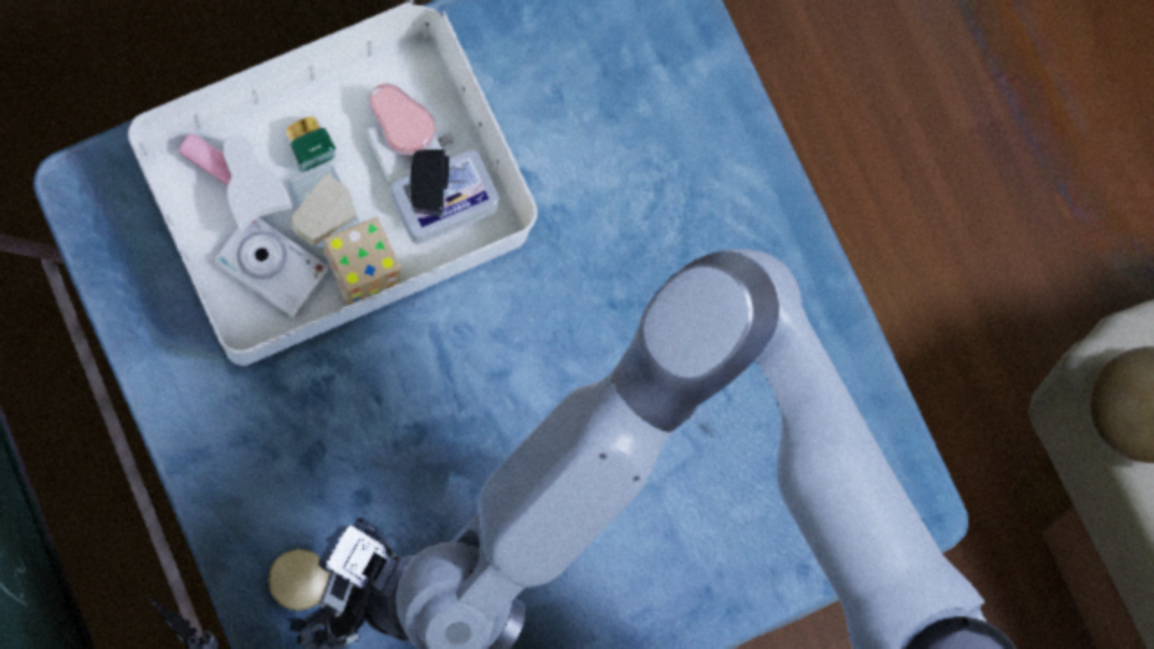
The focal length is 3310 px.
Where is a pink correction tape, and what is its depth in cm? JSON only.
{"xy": [419, 125], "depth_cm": 313.6}
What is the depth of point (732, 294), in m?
2.595
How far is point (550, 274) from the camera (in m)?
3.160
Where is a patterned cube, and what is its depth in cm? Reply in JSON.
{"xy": [359, 256], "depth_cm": 309.2}
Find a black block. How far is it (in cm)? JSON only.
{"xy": [426, 170], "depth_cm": 311.4}
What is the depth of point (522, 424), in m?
3.125
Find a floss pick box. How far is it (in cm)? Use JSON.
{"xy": [457, 211], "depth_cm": 313.1}
